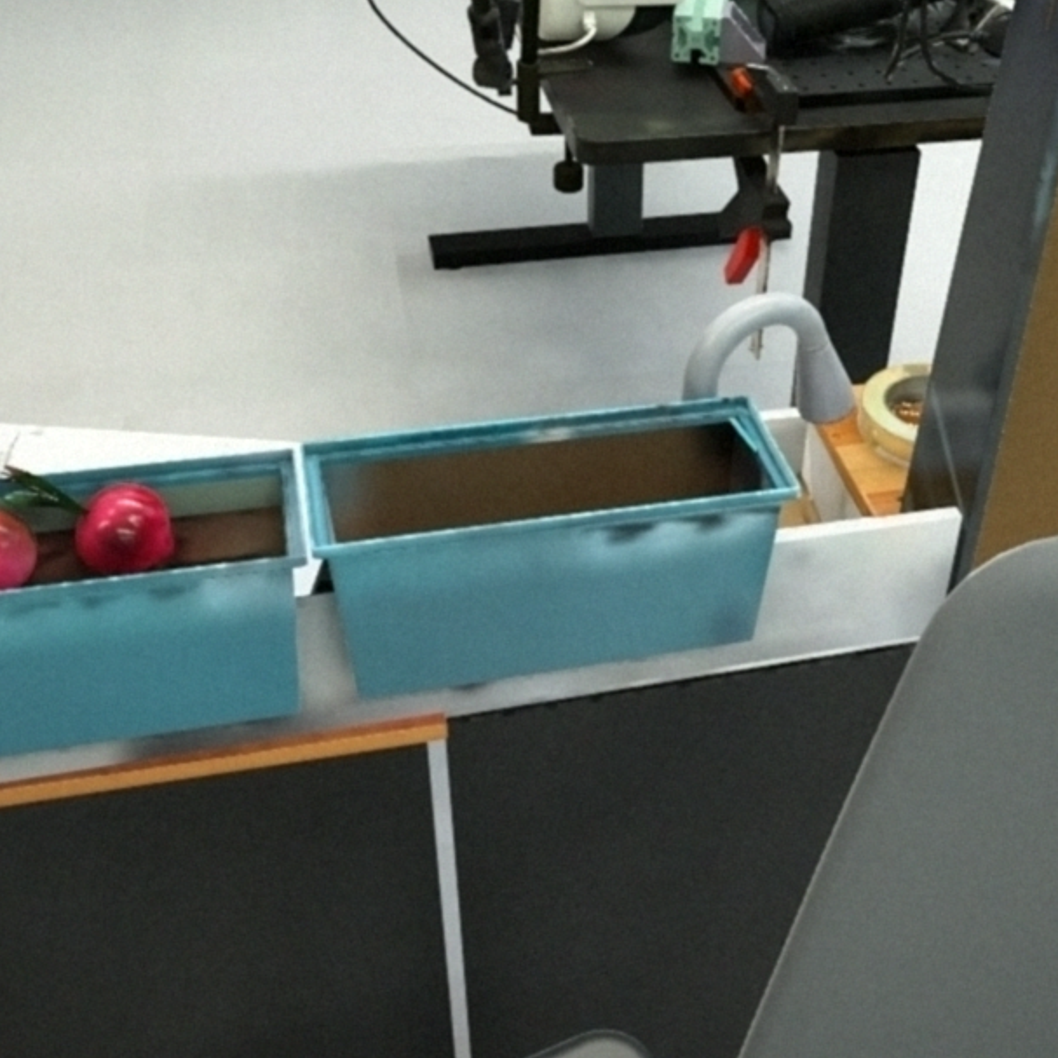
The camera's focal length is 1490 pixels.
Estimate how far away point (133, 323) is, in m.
2.262
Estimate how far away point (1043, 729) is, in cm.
39.7
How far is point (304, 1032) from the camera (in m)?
1.065
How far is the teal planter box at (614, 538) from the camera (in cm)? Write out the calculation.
Physical span ≈ 24.2 cm
Edges: (331, 571), (778, 520)
Span in pixels = √((778 - 331)² + (571 - 520)²) = 450 px
Depth = focal length · physical span / span in pixels = 1490 · 24.2 / 450 = 80.1 cm
